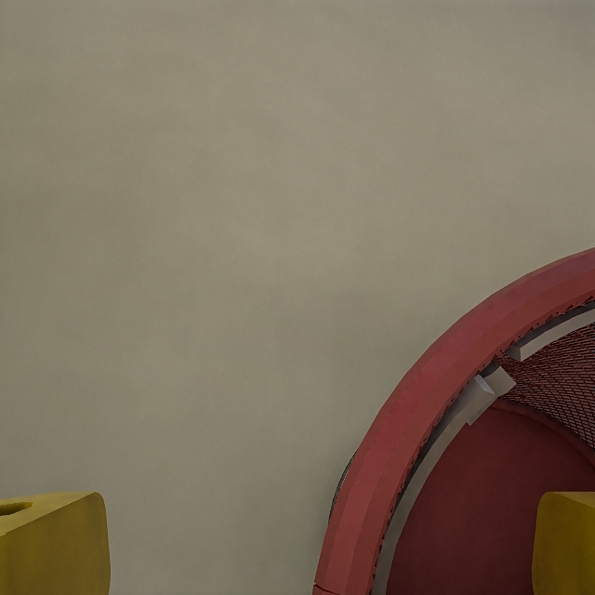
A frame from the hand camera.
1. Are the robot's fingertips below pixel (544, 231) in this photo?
yes
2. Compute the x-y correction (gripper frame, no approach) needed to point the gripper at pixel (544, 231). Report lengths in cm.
7.0 to the right / 2.6 up
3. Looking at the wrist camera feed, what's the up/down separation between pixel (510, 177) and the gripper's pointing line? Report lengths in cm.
4.2 up
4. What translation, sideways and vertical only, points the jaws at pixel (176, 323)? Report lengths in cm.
3.7 to the left / 0.2 up
